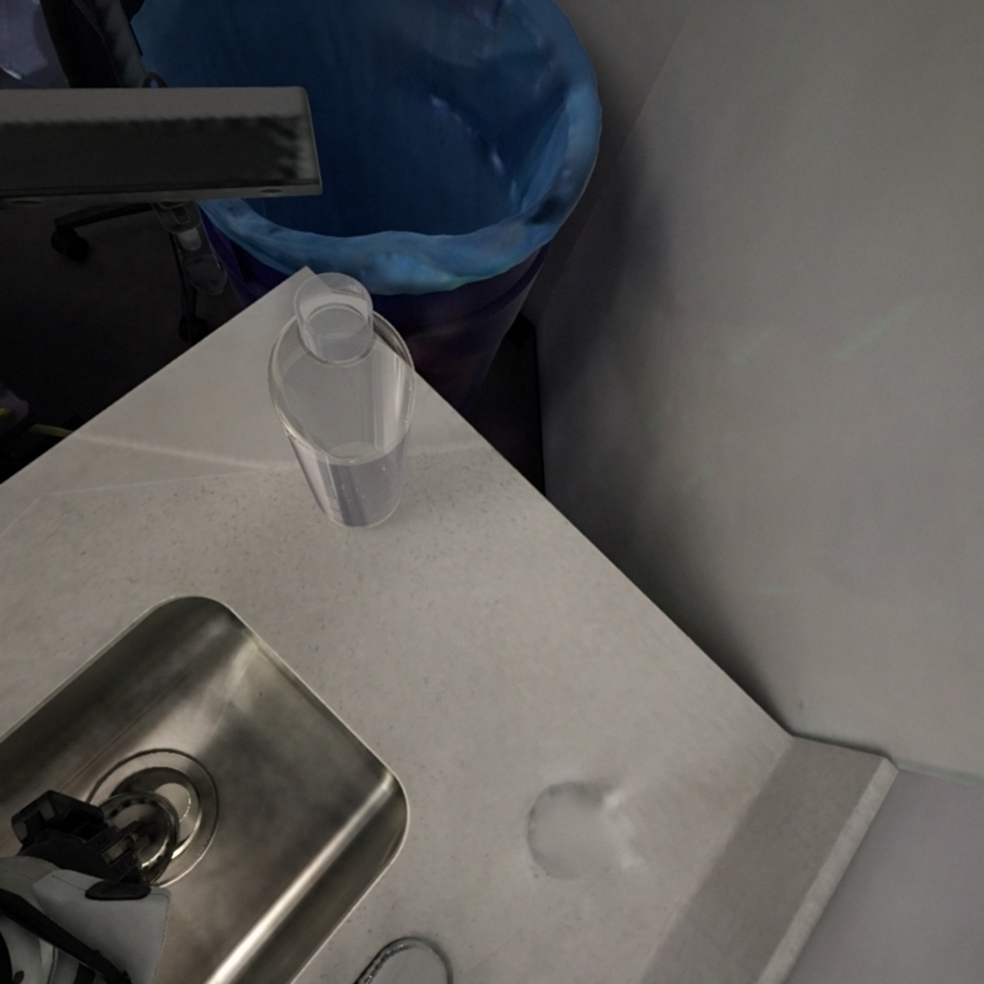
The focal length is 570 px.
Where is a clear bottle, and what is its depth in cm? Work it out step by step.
Pixel: (323, 423)
Endpoints: (281, 424), (412, 418)
Span in pixels = √((412 − 281)² + (424 − 418)²) = 131 px
True span ≈ 6.3 cm
Distance = focal length × true span ÷ span in pixels = 570 × 6.3 ÷ 131 = 27.4 cm
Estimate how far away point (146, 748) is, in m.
0.542
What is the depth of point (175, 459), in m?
0.470
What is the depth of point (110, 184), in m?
0.283
